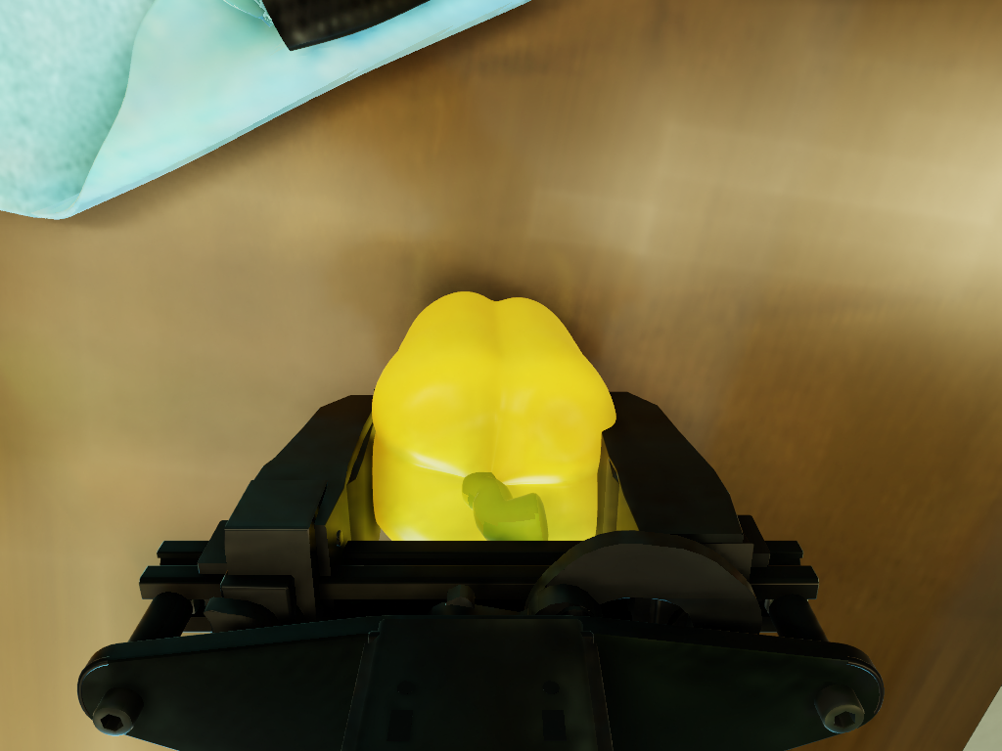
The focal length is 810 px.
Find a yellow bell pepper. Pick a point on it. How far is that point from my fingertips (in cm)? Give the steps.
Where the fingertips would meet: at (488, 446), depth: about 16.1 cm
Yellow bell pepper: at (459, 409), depth: about 13.3 cm
Forward = object depth - fingertip depth = 13.3 - 16.1 = -2.8 cm
Right of the fingertips: about -0.4 cm
Down from the fingertips: about -0.9 cm
Total distance = sqrt(forward^2 + right^2 + down^2) = sqrt((-2.8)^2 + (-0.4)^2 + (-0.9)^2) = 3.0 cm
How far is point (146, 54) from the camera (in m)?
0.15
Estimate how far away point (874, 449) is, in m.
0.20
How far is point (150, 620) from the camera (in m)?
0.11
